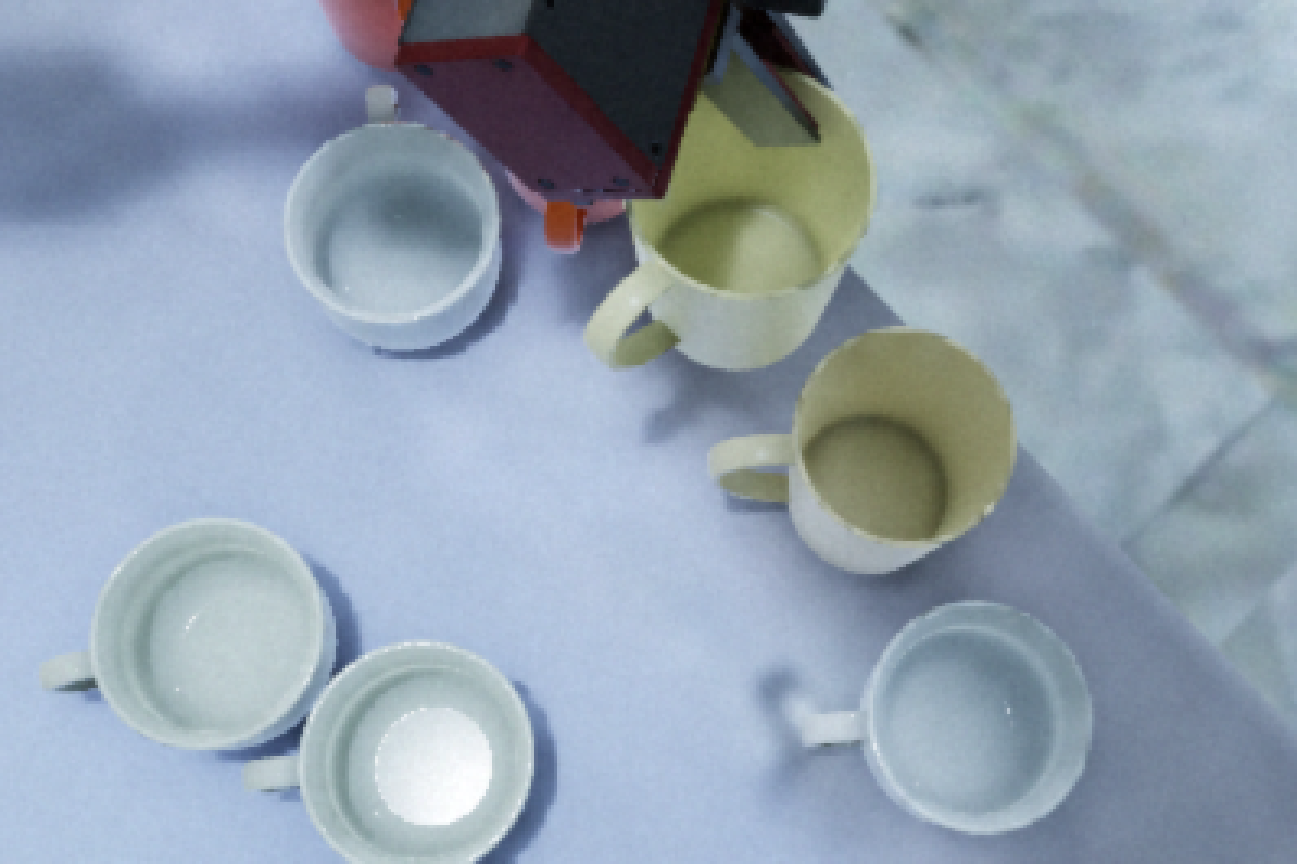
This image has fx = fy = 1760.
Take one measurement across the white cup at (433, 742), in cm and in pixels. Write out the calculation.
Physical size: about 8.4 cm
Edges: (329, 844), (504, 675)
Apparent size = sqrt((504 - 329)^2 + (844 - 675)^2) = 243 px
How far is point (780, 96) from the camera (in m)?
0.562
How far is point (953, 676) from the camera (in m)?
0.715
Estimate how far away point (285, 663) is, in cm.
70.1
